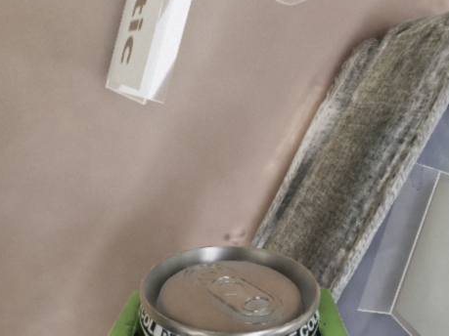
The Euclidean distance from the gripper fingertips to the plastic sign located at [152, 23] is 117 mm.
